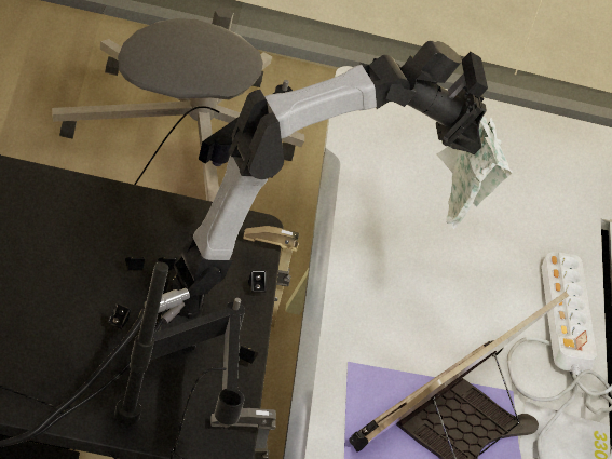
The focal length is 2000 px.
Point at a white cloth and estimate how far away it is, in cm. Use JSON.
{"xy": [484, 177], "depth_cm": 353.9}
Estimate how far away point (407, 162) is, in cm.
415.9
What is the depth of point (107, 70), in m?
5.324
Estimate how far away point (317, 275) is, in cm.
383.0
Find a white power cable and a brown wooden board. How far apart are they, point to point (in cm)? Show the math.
White power cable: pixel (597, 393), depth ≈ 371.9 cm
Brown wooden board: pixel (462, 429), depth ≈ 358.8 cm
Difference across the image ≈ 26.4 cm
Depth difference = 371.9 - 358.8 = 13.1 cm
Distance = sqrt(difference across the image^2 + depth difference^2) = sqrt(26.4^2 + 13.1^2) = 29.5 cm
